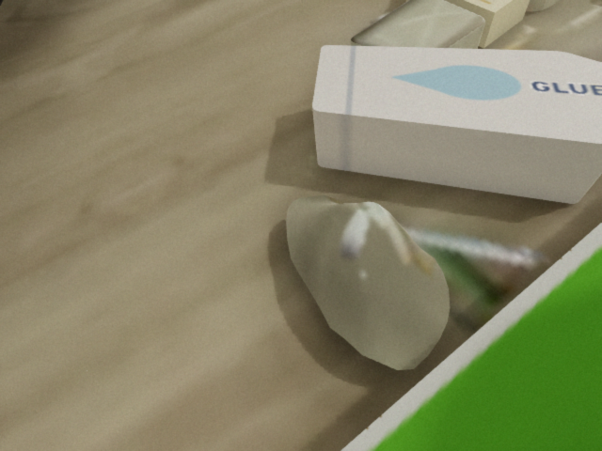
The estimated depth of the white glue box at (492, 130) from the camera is 12.5 centimeters.
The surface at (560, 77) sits 13.5 centimeters from the camera.
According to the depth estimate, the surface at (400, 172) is 15.2 centimeters from the camera.
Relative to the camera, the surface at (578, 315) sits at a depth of 8.4 centimeters.
